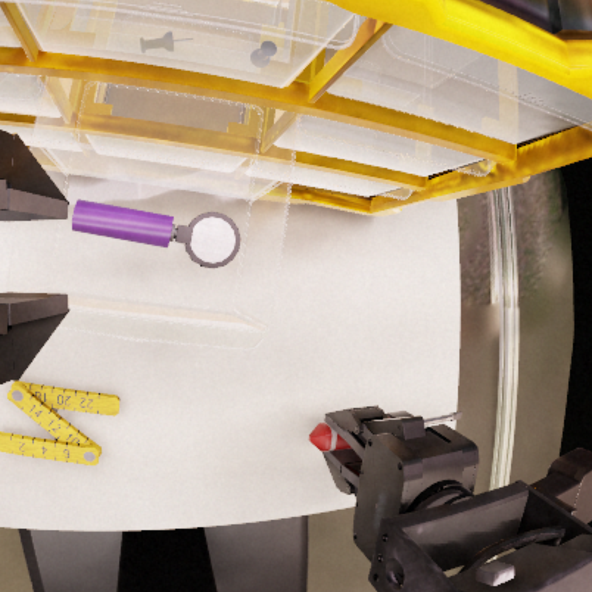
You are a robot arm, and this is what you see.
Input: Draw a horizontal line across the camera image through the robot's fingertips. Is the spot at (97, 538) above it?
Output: No.
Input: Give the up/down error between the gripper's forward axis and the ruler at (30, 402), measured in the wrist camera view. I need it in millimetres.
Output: Down 124 mm.
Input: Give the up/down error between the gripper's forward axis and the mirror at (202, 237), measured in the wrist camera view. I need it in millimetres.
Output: Up 11 mm.
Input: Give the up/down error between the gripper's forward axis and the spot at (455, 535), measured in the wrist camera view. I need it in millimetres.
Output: Down 141 mm.
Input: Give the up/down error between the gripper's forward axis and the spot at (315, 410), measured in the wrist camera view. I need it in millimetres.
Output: Down 141 mm.
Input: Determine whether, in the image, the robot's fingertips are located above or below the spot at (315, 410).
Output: Above.
